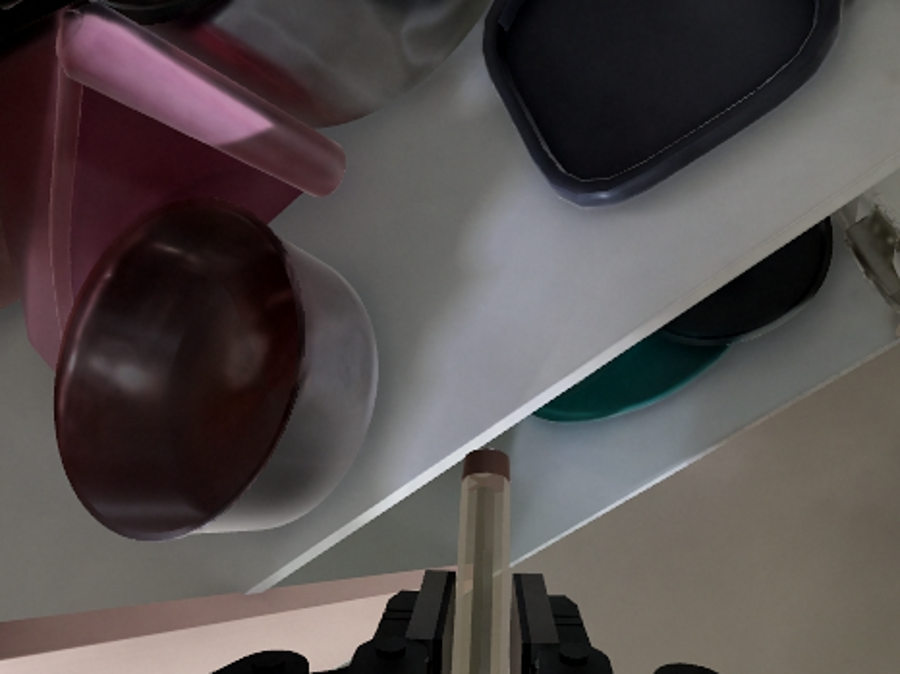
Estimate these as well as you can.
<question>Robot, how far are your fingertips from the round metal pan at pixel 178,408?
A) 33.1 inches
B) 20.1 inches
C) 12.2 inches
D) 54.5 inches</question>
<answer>C)</answer>
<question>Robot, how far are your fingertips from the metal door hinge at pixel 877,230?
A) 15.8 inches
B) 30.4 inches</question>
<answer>A)</answer>
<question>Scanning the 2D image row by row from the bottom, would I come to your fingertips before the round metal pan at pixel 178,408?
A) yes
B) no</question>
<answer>A)</answer>
